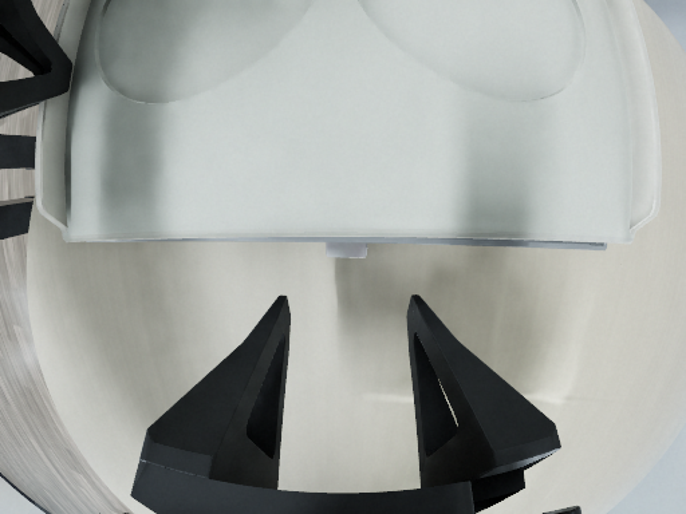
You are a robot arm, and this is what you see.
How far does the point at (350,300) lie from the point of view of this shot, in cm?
16.9 cm

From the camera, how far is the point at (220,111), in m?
0.079 m

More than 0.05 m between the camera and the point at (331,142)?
Yes

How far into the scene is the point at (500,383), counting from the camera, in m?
0.065 m

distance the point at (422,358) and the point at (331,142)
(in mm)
83 mm

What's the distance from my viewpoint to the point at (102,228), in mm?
86 mm

